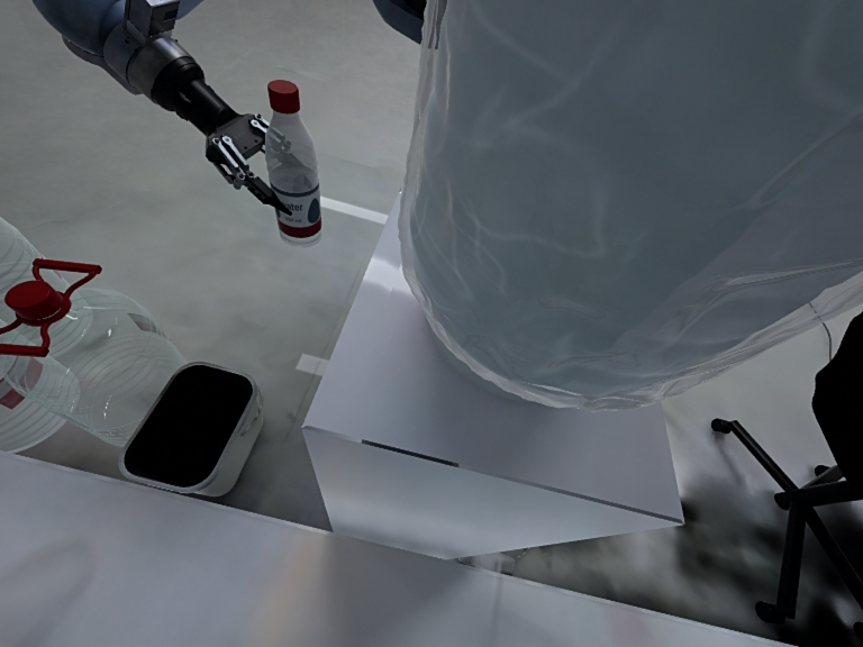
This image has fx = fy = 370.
object length the water bottle located at (285, 163) ... 184 mm
width across the water bottle located at (285, 163) ... 62 mm
estimated width of the waste bucket ... 259 mm
the black office chair located at (832, 411) / the water bottle located at (285, 163) distance ... 1314 mm
